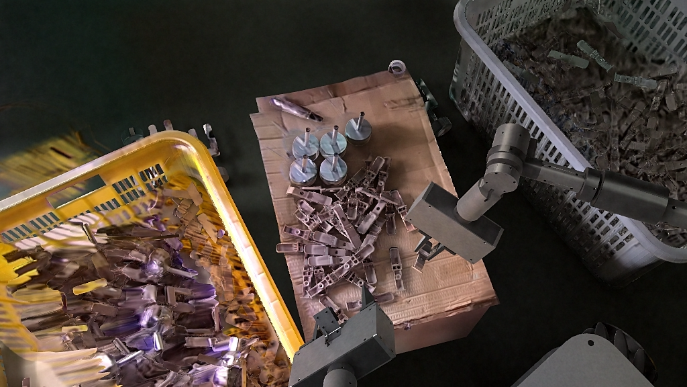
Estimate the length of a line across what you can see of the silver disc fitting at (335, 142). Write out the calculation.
Real size: about 6.4 cm
Endpoints: (320, 152), (344, 137)
Size in pixels = sqrt((344 - 320)^2 + (152 - 137)^2) = 28 px
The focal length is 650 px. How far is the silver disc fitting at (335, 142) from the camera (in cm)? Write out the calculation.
Depth = focal length * real size / size in pixels = 650 * 6.4 / 28 = 148.6 cm
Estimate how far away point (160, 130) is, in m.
1.874
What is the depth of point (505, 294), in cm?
168.6
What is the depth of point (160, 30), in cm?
201.5
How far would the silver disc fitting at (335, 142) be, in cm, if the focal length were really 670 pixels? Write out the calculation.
Depth = focal length * real size / size in pixels = 670 * 6.4 / 28 = 153.1 cm
